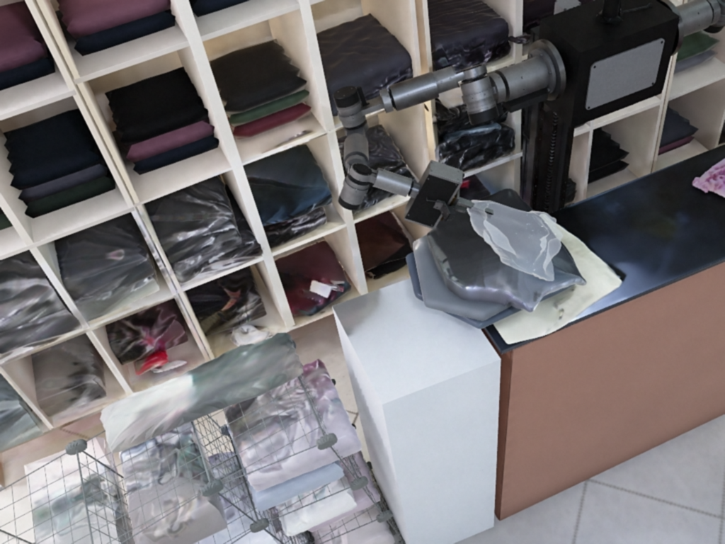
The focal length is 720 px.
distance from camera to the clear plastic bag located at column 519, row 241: 1.62 meters.
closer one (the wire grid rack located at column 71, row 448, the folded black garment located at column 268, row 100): The wire grid rack.
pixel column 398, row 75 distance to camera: 2.24 meters.
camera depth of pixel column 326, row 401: 1.88 meters.
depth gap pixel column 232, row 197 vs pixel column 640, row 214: 0.68 meters.
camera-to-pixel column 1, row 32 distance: 1.86 meters.
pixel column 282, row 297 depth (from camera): 2.63 meters.
